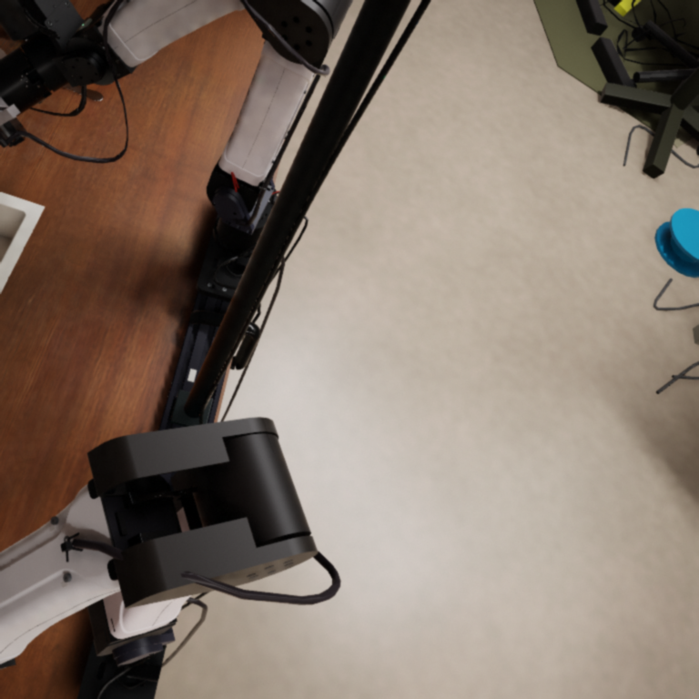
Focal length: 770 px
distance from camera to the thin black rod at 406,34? 1.4 feet
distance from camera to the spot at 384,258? 7.0 feet
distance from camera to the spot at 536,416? 6.7 feet
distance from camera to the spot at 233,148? 2.8 feet
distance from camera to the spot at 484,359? 6.8 feet
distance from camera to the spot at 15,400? 2.9 feet
